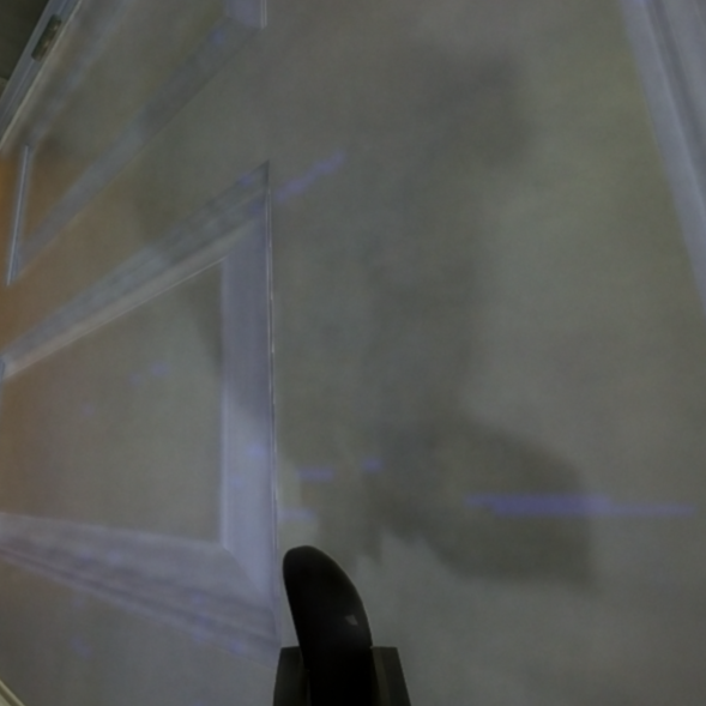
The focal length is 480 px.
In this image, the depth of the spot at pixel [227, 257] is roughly 28.7cm.
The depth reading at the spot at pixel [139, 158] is 39.3cm.
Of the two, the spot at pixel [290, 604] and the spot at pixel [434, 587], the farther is the spot at pixel [434, 587].
